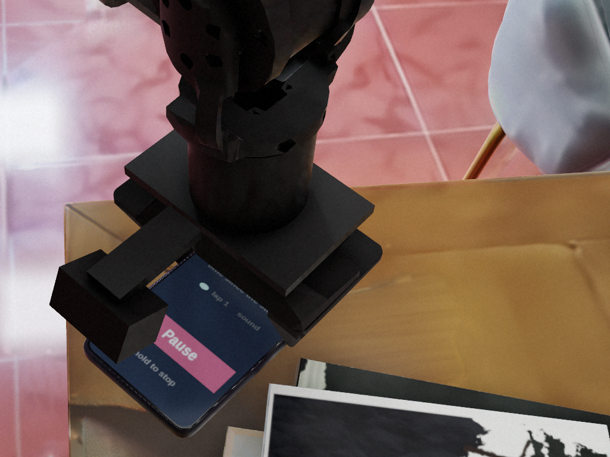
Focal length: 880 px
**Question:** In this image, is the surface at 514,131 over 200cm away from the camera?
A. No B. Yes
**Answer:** A

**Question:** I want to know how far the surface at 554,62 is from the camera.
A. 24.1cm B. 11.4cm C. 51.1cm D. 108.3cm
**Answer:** D

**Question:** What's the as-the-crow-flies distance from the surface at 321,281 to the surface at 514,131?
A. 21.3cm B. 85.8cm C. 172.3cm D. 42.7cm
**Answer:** B

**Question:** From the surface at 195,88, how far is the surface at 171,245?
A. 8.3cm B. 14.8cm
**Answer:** A

